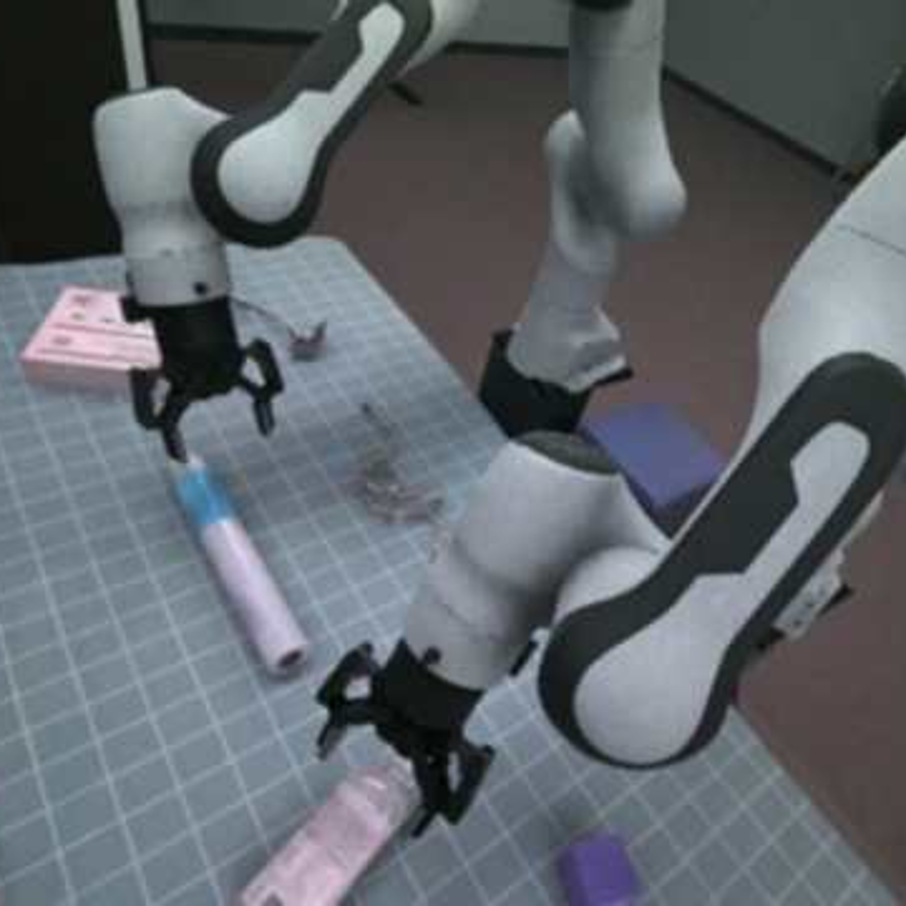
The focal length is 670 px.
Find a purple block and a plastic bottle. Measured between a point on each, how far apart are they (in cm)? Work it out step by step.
Purple block: pixel (597, 861), depth ≈ 59.5 cm
Plastic bottle: pixel (353, 811), depth ≈ 58.2 cm
Gap across the image ≈ 22.1 cm
Depth gap = 59.5 − 58.2 = 1.3 cm
Straight-line distance = √(gap across the image² + depth gap²) = √(22.1² + 1.3²) = 22.1 cm
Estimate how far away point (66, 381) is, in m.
0.887
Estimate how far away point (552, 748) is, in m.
0.708
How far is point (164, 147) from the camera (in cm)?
56.9
